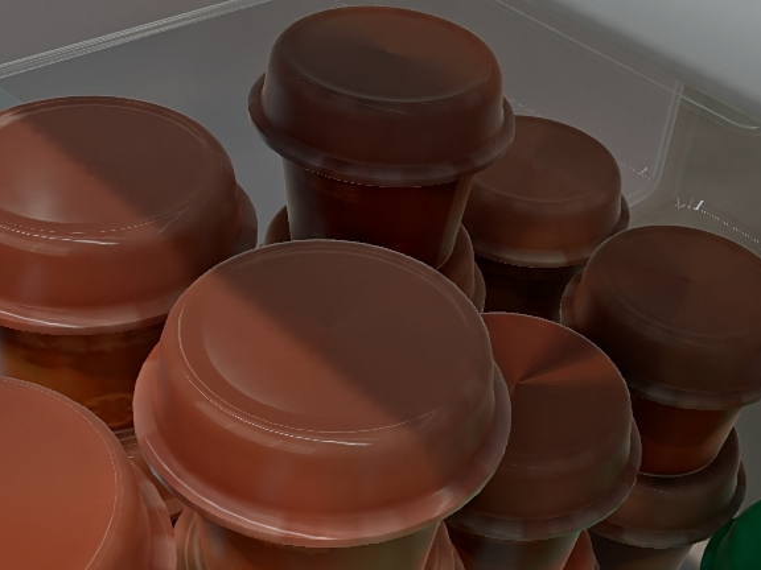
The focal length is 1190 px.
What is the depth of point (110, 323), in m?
0.199
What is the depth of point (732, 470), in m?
0.315
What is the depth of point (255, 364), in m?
0.176
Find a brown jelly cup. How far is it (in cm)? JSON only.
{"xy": [337, 341], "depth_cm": 18.2}
